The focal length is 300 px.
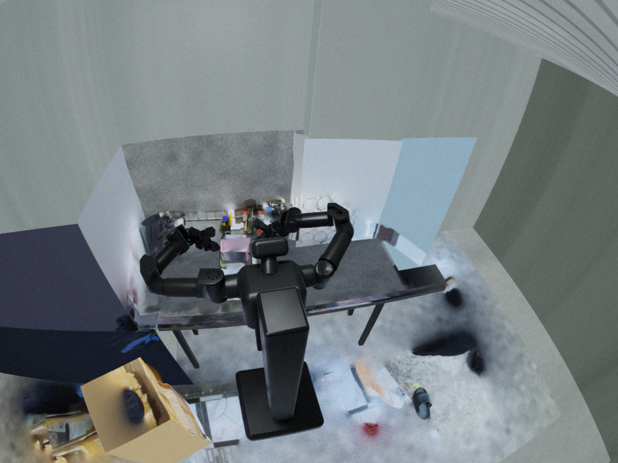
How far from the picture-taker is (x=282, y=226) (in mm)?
1521

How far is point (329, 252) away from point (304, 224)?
250 mm

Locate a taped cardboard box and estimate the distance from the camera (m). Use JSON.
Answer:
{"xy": [117, 400], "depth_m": 1.125}

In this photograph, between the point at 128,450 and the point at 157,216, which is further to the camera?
the point at 157,216

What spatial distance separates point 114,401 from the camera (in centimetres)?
111.9

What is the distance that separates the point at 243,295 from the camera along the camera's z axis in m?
1.08

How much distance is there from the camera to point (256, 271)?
3.820ft

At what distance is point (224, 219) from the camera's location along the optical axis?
1.84 metres

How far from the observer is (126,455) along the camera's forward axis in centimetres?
104.8

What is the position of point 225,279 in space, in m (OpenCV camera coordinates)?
(-0.333, 0.191, 1.147)

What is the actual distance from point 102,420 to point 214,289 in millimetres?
990

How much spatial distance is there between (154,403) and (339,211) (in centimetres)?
134.3

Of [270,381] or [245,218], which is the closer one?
[270,381]

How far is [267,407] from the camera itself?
6.166 ft

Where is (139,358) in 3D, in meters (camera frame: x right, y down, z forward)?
(-0.917, 0.692, 1.323)

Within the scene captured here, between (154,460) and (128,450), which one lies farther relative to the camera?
(154,460)

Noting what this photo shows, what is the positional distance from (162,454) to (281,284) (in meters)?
1.46

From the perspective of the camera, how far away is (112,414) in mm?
1063
